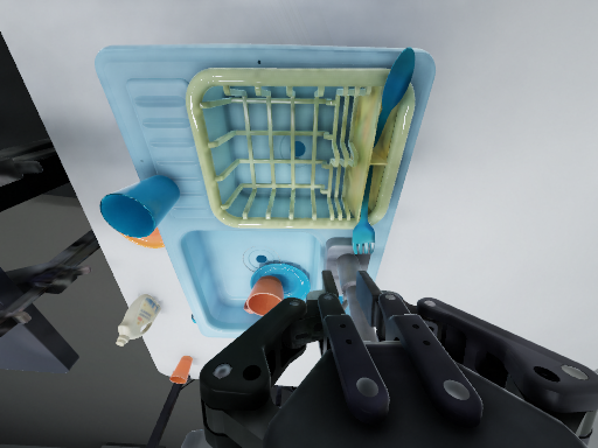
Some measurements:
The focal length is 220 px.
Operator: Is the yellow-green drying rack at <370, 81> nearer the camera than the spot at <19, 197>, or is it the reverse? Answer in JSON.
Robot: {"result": "yellow-green drying rack at <370, 81>"}
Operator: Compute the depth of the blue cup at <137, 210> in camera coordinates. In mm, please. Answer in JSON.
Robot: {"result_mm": 203}
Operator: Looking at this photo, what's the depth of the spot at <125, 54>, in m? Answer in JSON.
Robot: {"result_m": 0.164}
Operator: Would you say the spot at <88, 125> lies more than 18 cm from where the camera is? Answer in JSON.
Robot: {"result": true}
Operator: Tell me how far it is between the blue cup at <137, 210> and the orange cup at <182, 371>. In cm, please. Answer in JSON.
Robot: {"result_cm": 55.3}
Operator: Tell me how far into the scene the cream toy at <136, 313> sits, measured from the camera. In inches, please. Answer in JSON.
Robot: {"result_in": 16.8}
